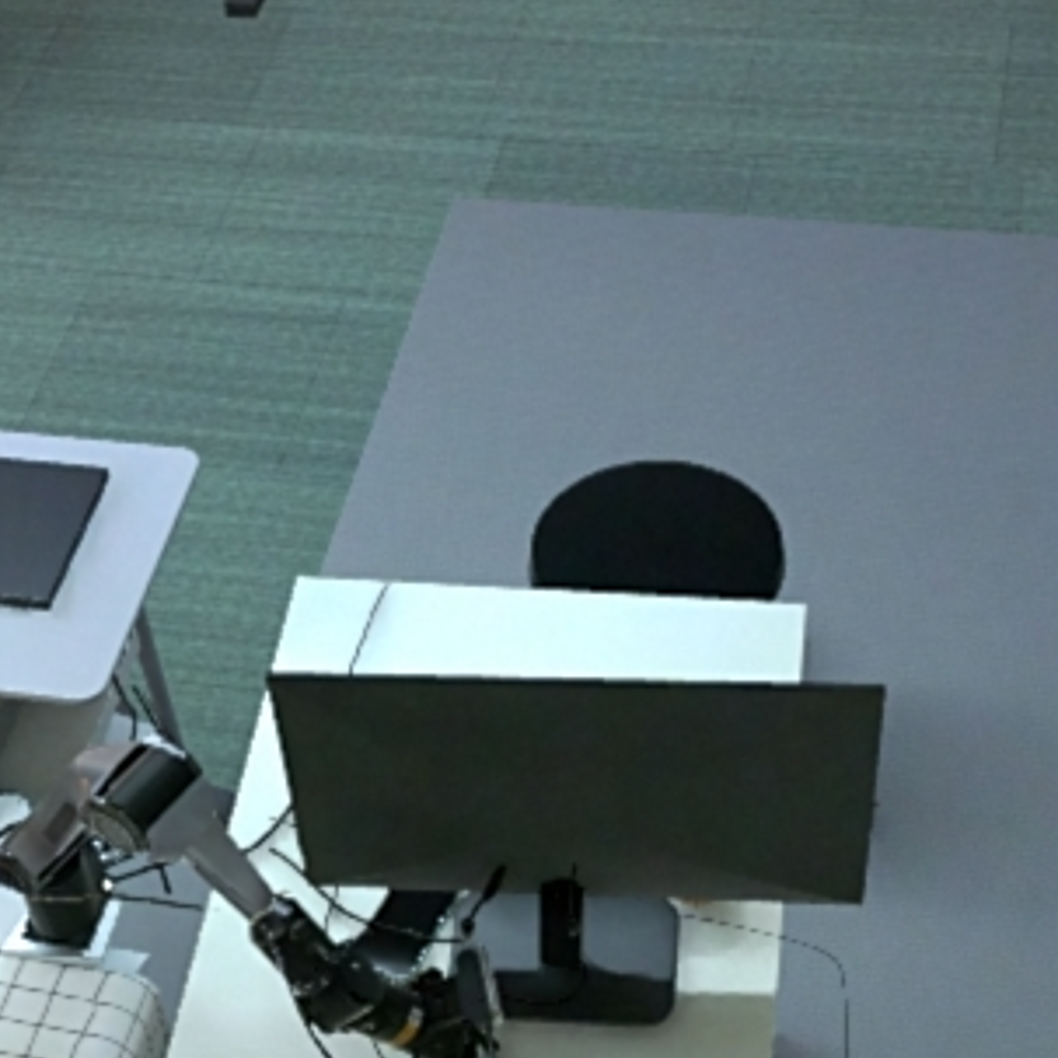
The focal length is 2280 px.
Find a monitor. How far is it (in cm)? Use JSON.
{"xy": [721, 797], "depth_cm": 209.5}
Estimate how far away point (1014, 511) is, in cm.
371.6
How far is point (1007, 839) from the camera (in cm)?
329.3
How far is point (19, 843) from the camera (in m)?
2.248
